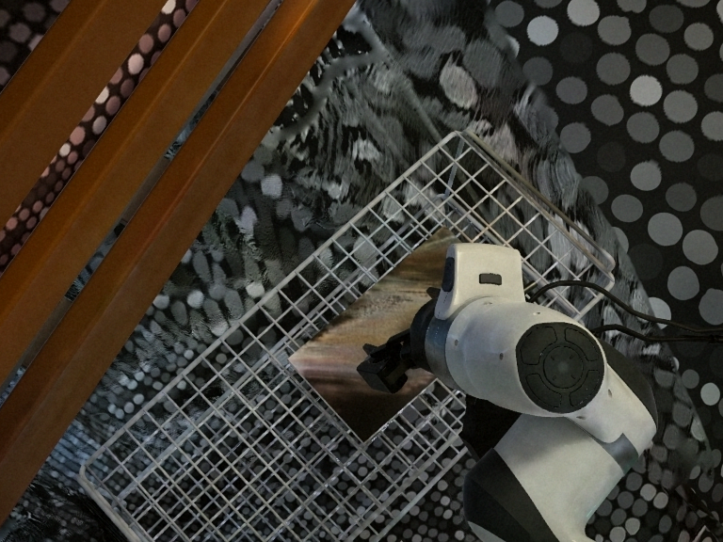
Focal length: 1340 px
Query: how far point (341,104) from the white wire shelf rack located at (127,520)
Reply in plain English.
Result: The distance from point (341,104) to the white wire shelf rack located at (127,520) is 0.66 m.
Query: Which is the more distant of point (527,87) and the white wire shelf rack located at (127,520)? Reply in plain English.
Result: Between the white wire shelf rack located at (127,520) and point (527,87), the one that lies farther from the camera is point (527,87).
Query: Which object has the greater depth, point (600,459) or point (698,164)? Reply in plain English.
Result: Given point (600,459) and point (698,164), the farther one from the lens is point (698,164).
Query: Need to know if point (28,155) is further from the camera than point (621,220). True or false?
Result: false
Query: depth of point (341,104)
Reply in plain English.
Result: The estimated depth of point (341,104) from the camera is 1.86 m.
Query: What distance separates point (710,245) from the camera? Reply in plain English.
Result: The scene depth at point (710,245) is 1.80 m.
